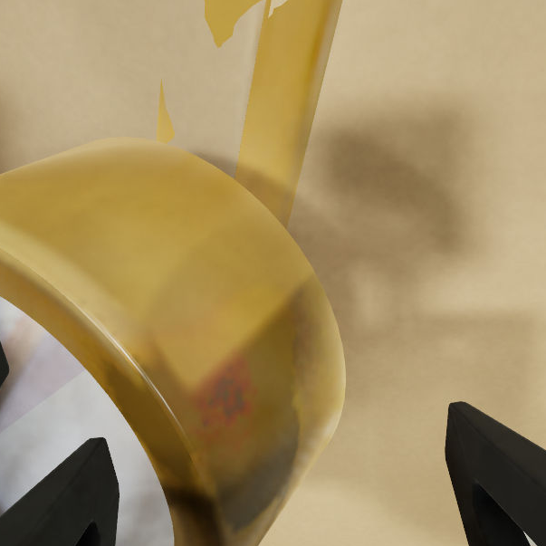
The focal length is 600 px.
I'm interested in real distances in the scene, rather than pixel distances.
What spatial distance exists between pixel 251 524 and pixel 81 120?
13.2 cm

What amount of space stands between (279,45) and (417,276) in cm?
8.4

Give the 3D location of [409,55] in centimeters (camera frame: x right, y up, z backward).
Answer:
(3.5, 5.6, -15.7)

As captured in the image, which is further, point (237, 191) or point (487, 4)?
point (487, 4)

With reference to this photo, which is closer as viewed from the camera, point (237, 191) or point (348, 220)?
point (237, 191)

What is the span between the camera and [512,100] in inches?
6.30

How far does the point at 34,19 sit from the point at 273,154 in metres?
0.07

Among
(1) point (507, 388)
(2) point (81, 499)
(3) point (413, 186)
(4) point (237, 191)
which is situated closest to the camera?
(2) point (81, 499)

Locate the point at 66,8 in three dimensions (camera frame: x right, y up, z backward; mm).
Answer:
(-55, 71, -166)

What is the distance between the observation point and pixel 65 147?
0.19m

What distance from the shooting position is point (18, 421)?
0.15m

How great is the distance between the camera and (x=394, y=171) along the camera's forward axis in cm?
17.7

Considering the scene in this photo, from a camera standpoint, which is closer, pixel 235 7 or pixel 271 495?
pixel 271 495

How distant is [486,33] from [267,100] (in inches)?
2.31

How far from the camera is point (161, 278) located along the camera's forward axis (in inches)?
3.75

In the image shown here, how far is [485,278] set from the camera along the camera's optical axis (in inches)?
7.64

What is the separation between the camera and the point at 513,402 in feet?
0.74

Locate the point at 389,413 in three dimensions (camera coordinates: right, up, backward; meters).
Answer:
(0.047, -0.056, -0.238)

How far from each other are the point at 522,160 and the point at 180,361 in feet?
0.41

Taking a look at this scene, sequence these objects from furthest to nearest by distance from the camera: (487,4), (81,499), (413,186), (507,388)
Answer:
(507,388), (413,186), (487,4), (81,499)

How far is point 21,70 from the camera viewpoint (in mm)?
179

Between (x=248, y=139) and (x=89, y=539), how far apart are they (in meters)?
0.12

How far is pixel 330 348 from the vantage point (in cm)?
12.1
